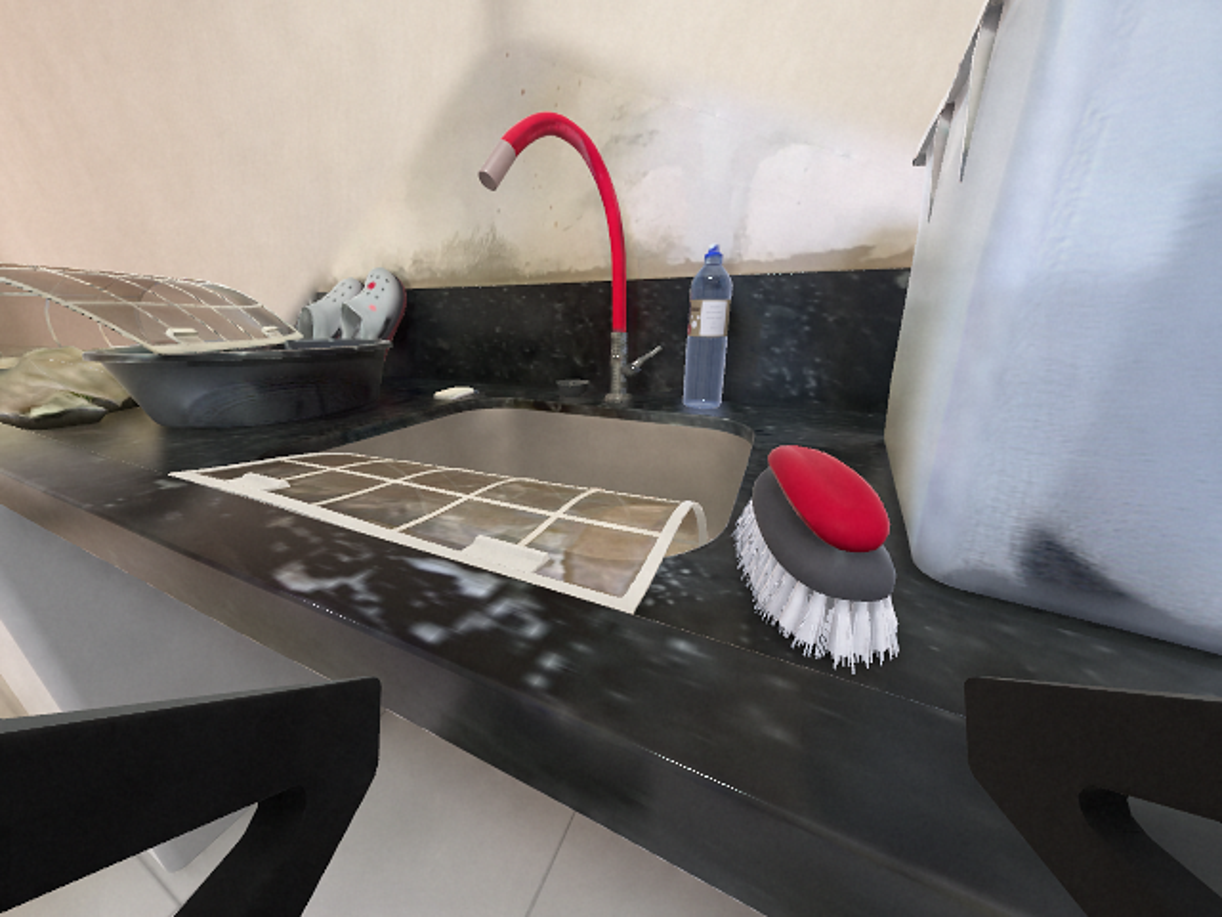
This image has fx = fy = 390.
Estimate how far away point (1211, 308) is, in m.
0.132
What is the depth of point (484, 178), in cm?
42.6
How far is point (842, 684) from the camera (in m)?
0.126
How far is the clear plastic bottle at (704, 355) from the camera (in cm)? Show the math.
Actual size ≈ 20.0 cm
Endpoints: (699, 408), (713, 263)
Apparent size = √((713 - 699)² + (408 - 263)²) = 146 px
Distance = focal length × actual size / apparent size = 390 × 20.0 / 146 = 53.4 cm
